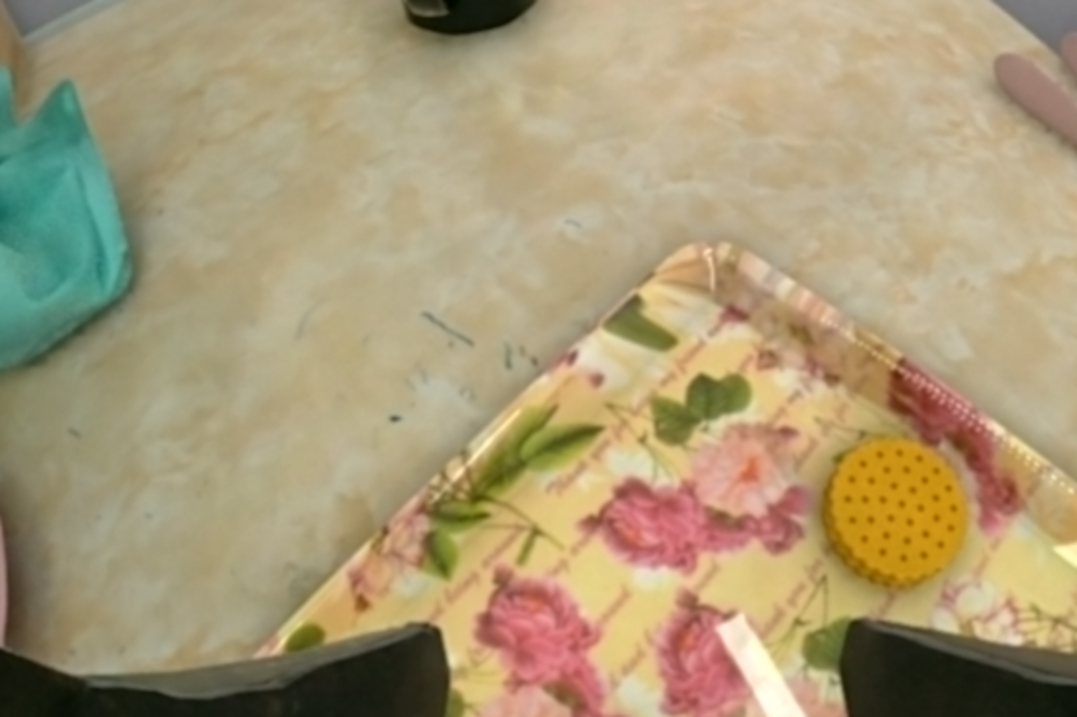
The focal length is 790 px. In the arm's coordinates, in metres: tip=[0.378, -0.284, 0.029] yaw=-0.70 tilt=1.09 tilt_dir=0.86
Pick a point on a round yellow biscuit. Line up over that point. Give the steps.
Round yellow biscuit: pixel (884, 534)
Where the gripper would land: (628, 705)
Error right in the picture ~ 0.077 m
Error up in the picture ~ 0.047 m
Picture right, in the arm's axes = (cos(yaw), sin(yaw)) = (cos(-0.70), sin(-0.70)) = (0.765, -0.644)
Picture up, in the arm's axes = (-sin(yaw), cos(yaw)) = (0.644, 0.765)
Move = error right * picture right + error up * picture up = 0.077 * (0.765, -0.644) + 0.047 * (0.644, 0.765) = (0.089, -0.014) m
Goal = tip + move = (0.378, -0.284) + (0.089, -0.014) = (0.467, -0.298) m
Distance to move = sqrt(0.089**2 + (-0.014)**2) = 0.090 m
Lined up already (within 0.02 m)? 0.090 >= 0.02, so no
